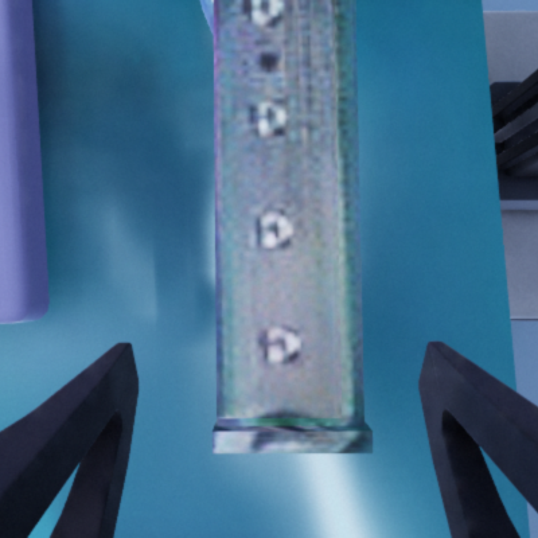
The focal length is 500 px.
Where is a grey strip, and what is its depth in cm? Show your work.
Location: (262, 215)
Opposite edges: (215, 226), (360, 226)
Apparent span = 360 - 215 = 145 px
True span ≈ 3.7 cm
Depth = focal length * true span / apparent span = 500 * 3.7 / 145 = 12.8 cm
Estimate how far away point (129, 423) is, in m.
0.110
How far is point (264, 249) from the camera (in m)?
0.129
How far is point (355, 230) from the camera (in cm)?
13.0
